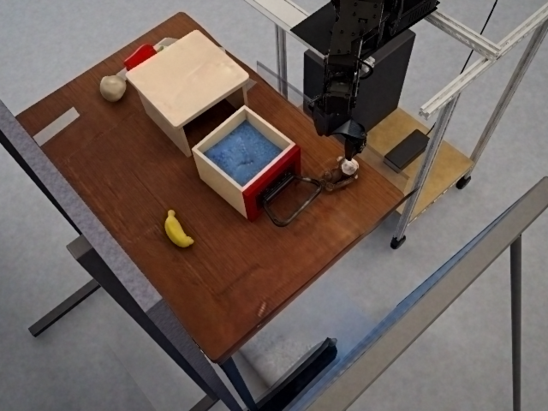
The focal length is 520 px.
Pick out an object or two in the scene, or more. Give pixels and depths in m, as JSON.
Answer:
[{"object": "yellow banana", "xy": [179, 235], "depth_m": 0.790}, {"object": "open drawer", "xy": [277, 181], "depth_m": 0.791}, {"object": "cream drawer box", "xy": [197, 70], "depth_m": 0.844}, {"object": "brown monkey", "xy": [334, 177], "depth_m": 0.833}]

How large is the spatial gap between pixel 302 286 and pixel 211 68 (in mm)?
381

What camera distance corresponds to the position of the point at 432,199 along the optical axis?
1447mm

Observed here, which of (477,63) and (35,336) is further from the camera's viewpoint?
(35,336)

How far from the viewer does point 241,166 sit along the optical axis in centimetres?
82.3

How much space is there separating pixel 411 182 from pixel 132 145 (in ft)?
2.810

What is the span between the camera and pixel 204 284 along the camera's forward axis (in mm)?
774

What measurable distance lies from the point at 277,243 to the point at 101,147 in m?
0.364

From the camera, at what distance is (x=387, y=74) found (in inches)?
54.25

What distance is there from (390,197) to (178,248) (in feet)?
1.134

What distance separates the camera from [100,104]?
37.49 inches

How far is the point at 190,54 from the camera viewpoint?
86.2 centimetres

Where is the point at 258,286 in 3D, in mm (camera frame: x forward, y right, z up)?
(769, -24, -120)

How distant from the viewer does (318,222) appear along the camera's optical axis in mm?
816

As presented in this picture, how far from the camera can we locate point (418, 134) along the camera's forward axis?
4.946ft

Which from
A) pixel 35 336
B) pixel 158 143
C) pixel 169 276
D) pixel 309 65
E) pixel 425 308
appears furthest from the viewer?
pixel 35 336

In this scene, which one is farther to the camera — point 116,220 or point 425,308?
point 116,220

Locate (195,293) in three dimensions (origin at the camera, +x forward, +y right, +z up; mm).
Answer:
(768, -117, -131)
